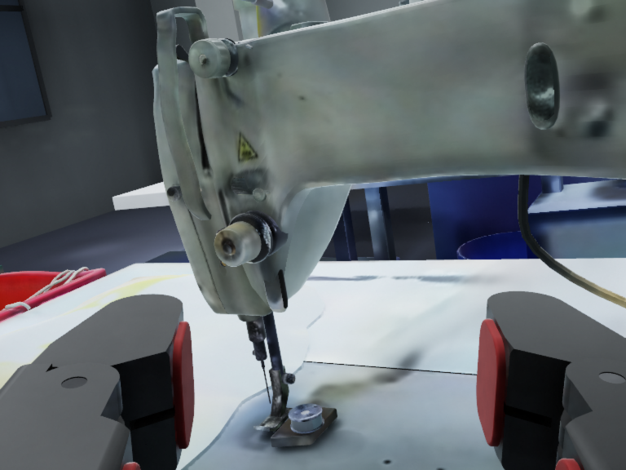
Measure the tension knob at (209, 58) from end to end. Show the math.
Physical size ≈ 1.9 cm
Opposite edges: (188, 58), (230, 58)
Apparent size = 230 − 188 = 42 px
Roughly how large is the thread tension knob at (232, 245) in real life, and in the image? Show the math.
Physical size ≈ 2.3 cm
Opposite edges: (216, 254), (258, 233)
Apparent size = √((258 − 216)² + (254 − 233)²) = 47 px
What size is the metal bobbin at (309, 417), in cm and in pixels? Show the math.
Physical size ≈ 1.9 cm
Opposite edges: (291, 421), (321, 415)
Apparent size = √((321 − 291)² + (421 − 415)²) = 31 px
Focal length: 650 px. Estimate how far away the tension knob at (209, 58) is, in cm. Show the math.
Distance = focal length × physical size ÷ apparent size = 650 × 1.9 ÷ 42 = 29.4 cm
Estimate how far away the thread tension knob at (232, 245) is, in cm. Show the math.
Distance = focal length × physical size ÷ apparent size = 650 × 2.3 ÷ 47 = 31.8 cm
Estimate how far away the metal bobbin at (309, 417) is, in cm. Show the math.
Distance = focal length × physical size ÷ apparent size = 650 × 1.9 ÷ 31 = 39.8 cm
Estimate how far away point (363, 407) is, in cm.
41.4
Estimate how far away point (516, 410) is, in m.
0.18
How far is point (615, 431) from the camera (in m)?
0.13
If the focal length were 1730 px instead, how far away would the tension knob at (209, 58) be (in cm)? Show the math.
Distance = focal length × physical size ÷ apparent size = 1730 × 1.9 ÷ 42 = 78.3 cm
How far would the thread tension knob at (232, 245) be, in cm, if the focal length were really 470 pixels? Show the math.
Distance = focal length × physical size ÷ apparent size = 470 × 2.3 ÷ 47 = 23.0 cm
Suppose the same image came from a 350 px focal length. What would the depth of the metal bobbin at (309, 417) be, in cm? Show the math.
Distance = focal length × physical size ÷ apparent size = 350 × 1.9 ÷ 31 = 21.5 cm
